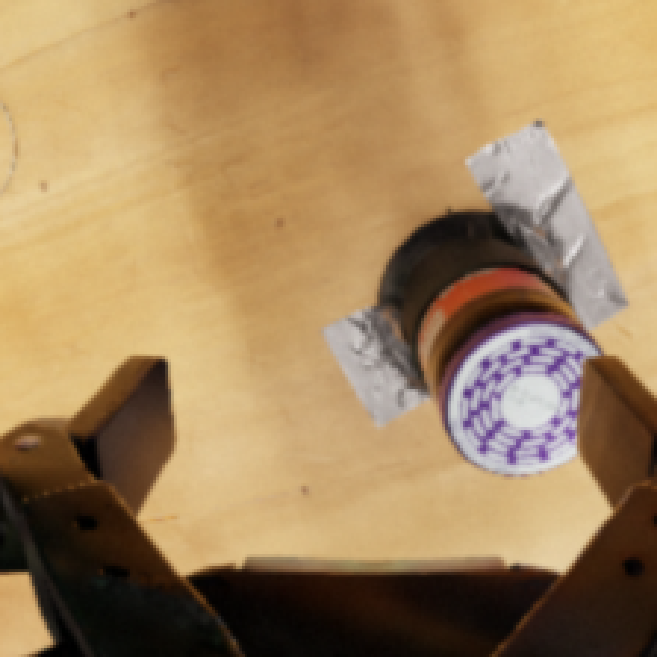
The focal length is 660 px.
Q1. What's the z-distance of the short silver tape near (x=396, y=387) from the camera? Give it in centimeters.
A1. The short silver tape near (x=396, y=387) sits about 38.5 centimeters away.

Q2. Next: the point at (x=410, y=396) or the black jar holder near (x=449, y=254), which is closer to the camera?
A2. Going with the black jar holder near (x=449, y=254).

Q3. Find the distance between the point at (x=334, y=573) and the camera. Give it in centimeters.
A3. 7.0 centimeters.

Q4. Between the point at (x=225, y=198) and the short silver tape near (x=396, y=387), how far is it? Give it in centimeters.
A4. They're about 14.6 centimeters apart.

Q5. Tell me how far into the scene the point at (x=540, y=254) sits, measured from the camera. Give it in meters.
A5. Looks like 0.350 meters.

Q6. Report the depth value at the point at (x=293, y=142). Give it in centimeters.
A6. Estimated at 34.4 centimeters.

